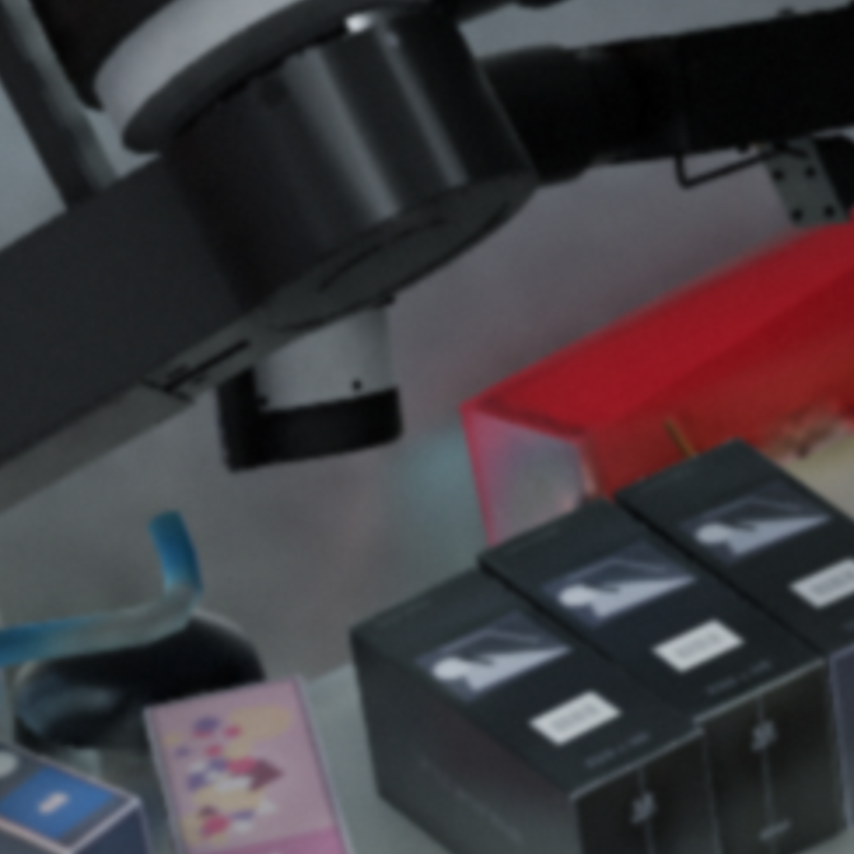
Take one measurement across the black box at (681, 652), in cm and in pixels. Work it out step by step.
Actual size ~ 20.8 cm
Edges: (574, 511), (825, 841)
Size in the image = sqrt((825 - 574)**2 + (841 - 511)**2) = 415 px
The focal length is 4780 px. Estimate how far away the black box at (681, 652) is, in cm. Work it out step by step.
Distance = focal length * actual size / size in the image = 4780 * 20.8 / 415 = 239.6 cm
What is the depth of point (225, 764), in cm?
220.6
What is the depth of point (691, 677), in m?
2.181
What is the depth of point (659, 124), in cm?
157.3
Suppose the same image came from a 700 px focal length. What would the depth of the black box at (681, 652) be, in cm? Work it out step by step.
Distance = focal length * actual size / size in the image = 700 * 20.8 / 415 = 35.1 cm
